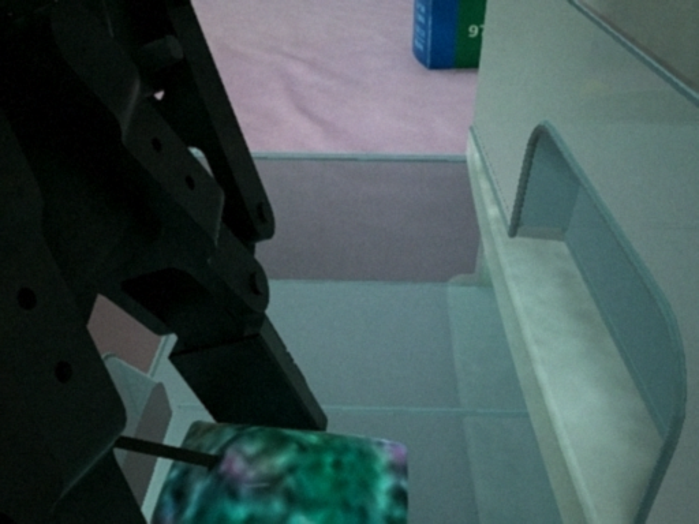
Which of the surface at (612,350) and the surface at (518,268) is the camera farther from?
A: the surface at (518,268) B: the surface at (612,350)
A: the surface at (518,268)

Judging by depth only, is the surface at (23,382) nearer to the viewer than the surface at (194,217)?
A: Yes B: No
A: Yes

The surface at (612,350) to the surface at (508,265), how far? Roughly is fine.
3 cm

